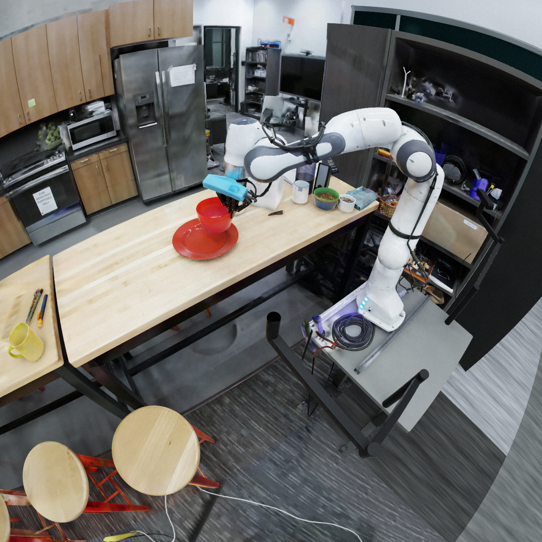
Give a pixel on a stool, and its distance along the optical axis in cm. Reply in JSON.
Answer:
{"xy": [150, 452], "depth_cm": 73.2}

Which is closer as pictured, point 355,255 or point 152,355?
point 355,255

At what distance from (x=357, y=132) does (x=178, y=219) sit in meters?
0.824

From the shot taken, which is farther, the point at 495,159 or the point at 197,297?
the point at 495,159

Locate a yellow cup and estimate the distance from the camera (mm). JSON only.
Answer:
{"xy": [18, 340], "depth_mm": 589}

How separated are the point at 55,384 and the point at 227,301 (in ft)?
4.875

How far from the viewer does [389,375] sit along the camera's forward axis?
2.904ft

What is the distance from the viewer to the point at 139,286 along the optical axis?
85.6cm

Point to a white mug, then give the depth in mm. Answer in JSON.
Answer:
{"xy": [302, 193], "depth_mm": 1192}

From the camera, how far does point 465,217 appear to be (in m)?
1.285

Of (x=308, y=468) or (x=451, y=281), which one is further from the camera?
(x=451, y=281)

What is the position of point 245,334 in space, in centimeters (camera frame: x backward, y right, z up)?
(-186.0, -17.6, -44.4)

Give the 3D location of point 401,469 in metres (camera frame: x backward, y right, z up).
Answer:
(-1.198, 0.780, -1.192)

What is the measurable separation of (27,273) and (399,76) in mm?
2300

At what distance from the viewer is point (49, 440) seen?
1.106m

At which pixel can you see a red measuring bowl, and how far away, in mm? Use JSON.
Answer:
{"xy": [213, 210], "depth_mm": 1000}

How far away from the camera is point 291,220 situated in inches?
45.15

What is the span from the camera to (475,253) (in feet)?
4.369

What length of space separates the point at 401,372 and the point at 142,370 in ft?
4.208

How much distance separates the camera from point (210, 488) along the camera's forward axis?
3.677 feet

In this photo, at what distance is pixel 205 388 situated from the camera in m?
1.555
